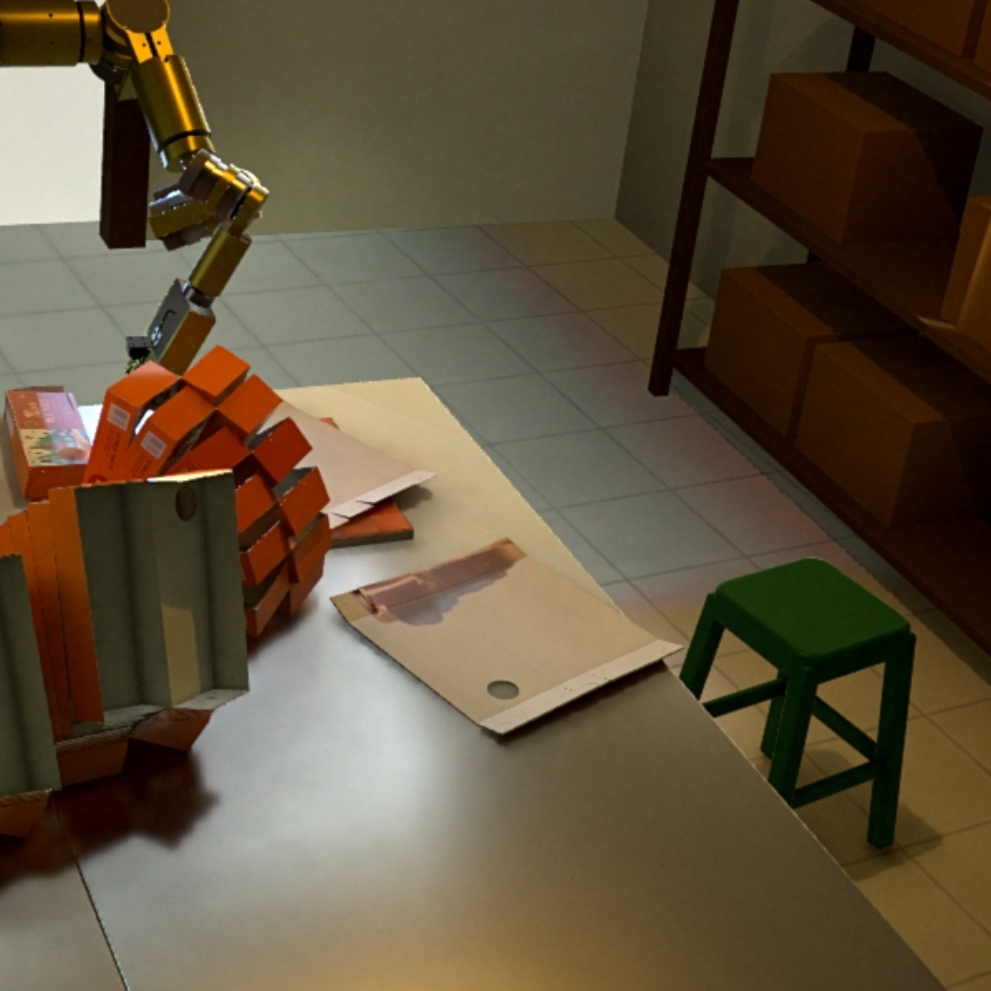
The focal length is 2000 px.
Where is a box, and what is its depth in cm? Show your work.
Pixel: (133, 572)
Endpoints: (140, 479), (166, 709)
Apparent span = sqrt((166 - 140)^2 + (709 - 479)^2) = 231 px
Physical span ≈ 24.8 cm
Distance = focal length * physical span / apparent span = 2000 * 24.8 / 231 = 214.7 cm
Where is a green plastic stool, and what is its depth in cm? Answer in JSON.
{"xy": [773, 612], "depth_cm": 324.3}
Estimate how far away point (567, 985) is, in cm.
201.7
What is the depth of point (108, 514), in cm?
213.6
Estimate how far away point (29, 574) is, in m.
2.134
